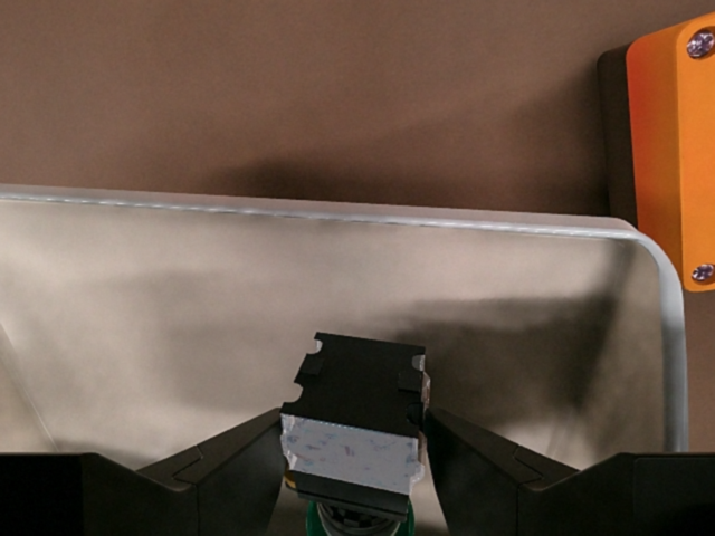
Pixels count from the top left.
Straight-line distance, the green button at column 356, row 479 to the spot at column 17, row 27: 29.9 centimeters.
Straight-line distance, the spot at column 356, row 112 to the spot at column 36, row 77: 20.2 centimeters.
Straight-line distance, the spot at column 278, row 298 to the spot at column 635, row 132: 13.6 centimeters.
Straight-line distance, the spot at column 468, row 370 to the spot at column 210, row 347: 10.0 centimeters.
Subtracting the depth of the spot at column 278, row 298 from that of the spot at column 356, row 112 gives 5.2 centimeters.
